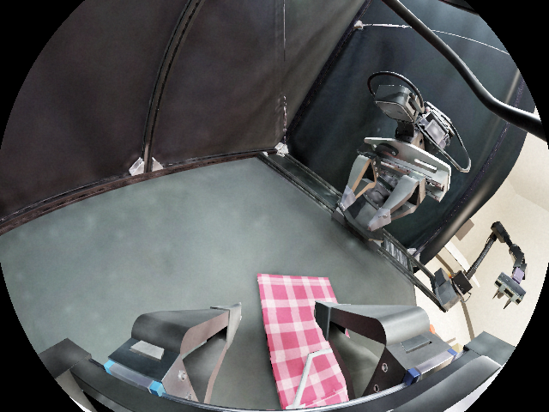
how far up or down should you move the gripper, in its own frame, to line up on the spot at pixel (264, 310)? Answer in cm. down 8.4
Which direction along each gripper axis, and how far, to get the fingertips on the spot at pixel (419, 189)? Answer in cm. right 17.0; up 8.7; forward 6.7
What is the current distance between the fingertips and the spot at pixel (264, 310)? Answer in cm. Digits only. 15.7
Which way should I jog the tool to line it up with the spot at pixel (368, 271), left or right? right
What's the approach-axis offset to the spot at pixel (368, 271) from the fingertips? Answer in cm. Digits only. 33.6
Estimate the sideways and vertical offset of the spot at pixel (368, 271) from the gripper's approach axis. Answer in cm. right 24.9; down 11.2
